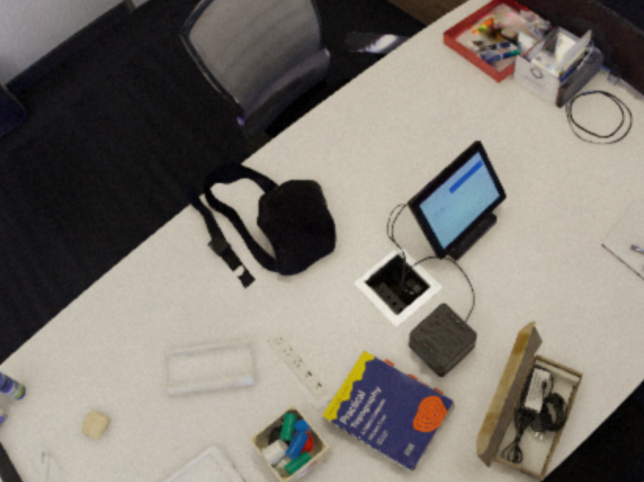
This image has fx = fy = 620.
**Would you mind estimating how wide the blue book near (x=372, y=396) is? Reply in plain English.**
Probably around 0.8 feet.

**what's the real distance the blue book near (x=372, y=396) to the black bag near (x=296, y=226)
Reply in plain English.**
roughly 1.6 feet

**Estimate how far from the lens the black bag near (x=296, y=226) is. Reply in plain English.**
5.2 feet.

